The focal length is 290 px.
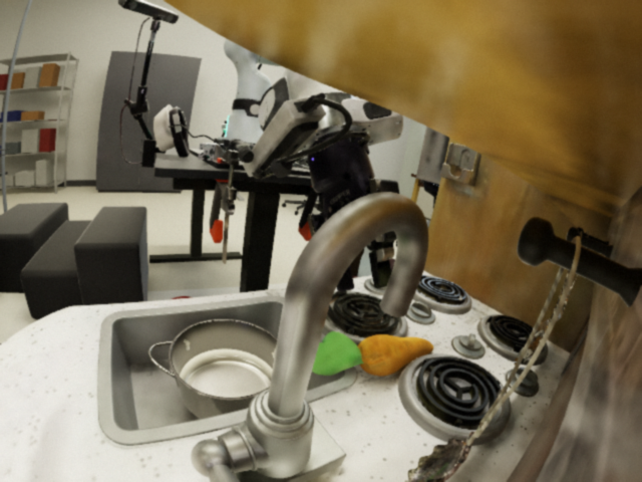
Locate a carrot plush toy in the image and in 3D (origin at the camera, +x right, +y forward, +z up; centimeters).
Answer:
(402,351), at (8.6, 27.8, -11.7)

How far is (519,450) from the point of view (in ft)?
0.57

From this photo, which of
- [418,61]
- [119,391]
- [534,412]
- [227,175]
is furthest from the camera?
[227,175]

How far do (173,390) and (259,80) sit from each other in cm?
84.8

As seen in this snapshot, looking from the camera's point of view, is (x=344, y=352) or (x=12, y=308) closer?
(x=344, y=352)

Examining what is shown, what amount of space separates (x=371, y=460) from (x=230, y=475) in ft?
0.40

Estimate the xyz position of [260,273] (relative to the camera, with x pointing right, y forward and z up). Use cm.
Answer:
(-17.2, 79.4, -9.2)

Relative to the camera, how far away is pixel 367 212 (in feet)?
0.37

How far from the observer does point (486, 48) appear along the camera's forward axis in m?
0.04

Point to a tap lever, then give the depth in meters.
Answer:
[228,451], 0.123 meters

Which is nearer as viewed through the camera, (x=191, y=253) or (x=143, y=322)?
(x=143, y=322)

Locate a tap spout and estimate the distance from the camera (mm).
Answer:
[349,226], 110 mm

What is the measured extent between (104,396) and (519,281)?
60.6cm

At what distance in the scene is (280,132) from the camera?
0.801ft

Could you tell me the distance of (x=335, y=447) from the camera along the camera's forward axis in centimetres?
17.1

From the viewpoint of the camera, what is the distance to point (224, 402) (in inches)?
8.70

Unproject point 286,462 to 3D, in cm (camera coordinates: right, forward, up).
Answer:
(-2.0, 13.2, -12.9)

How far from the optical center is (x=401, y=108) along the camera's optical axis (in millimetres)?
132

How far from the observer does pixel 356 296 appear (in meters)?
0.41

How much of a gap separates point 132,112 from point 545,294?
963 millimetres
